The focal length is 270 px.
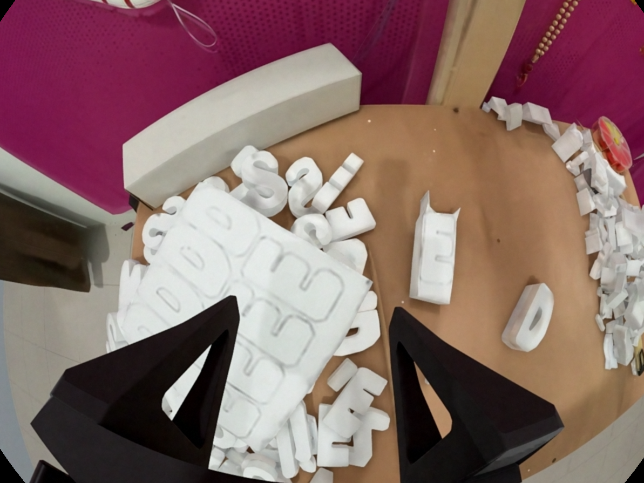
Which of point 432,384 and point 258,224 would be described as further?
point 258,224

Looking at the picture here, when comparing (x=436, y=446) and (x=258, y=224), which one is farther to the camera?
(x=258, y=224)

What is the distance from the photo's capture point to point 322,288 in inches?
6.51

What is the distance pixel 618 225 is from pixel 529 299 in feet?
0.630

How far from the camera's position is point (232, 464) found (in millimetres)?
189

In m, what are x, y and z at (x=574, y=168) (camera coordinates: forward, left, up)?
(0.244, -0.349, 0.099)

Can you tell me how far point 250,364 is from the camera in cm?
15.7

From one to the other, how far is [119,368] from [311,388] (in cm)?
19.7

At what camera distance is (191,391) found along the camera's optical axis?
0.264 feet

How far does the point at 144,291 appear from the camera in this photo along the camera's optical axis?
0.564ft

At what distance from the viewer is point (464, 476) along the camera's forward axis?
38 millimetres

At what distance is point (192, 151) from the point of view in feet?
0.753

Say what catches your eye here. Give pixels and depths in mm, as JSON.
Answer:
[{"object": "long white cardboard box", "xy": [176, 137], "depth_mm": 226}, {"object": "white block", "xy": [427, 270], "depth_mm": 215}, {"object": "gold bead garland", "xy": [544, 40], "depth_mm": 230}]

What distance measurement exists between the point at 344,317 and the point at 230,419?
0.108 m

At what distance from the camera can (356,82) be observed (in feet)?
0.786

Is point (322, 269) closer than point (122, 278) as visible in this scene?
Yes

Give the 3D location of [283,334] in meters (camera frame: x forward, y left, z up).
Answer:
(0.160, 0.024, -0.058)
